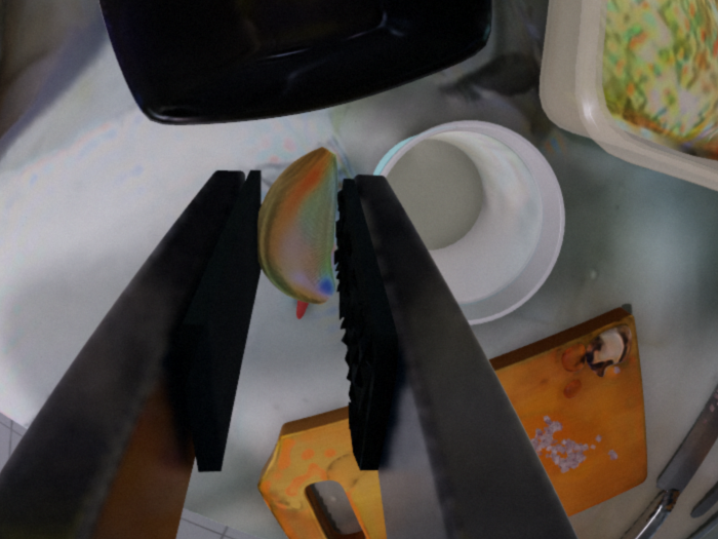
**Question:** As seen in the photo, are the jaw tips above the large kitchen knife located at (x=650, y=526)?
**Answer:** Yes.

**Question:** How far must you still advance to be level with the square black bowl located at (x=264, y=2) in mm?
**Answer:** 154 millimetres.

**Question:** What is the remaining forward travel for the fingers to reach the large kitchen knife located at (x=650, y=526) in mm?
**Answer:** 63 millimetres.

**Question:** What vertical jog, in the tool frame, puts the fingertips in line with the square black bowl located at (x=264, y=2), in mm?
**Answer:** 54 millimetres up.

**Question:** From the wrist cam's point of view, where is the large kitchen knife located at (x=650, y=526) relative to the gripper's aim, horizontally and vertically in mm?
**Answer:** 247 millimetres to the right, 263 millimetres down.

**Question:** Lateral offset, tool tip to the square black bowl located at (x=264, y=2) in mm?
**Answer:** 21 millimetres to the left.

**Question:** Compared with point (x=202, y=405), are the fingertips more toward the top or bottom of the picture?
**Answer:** Top.

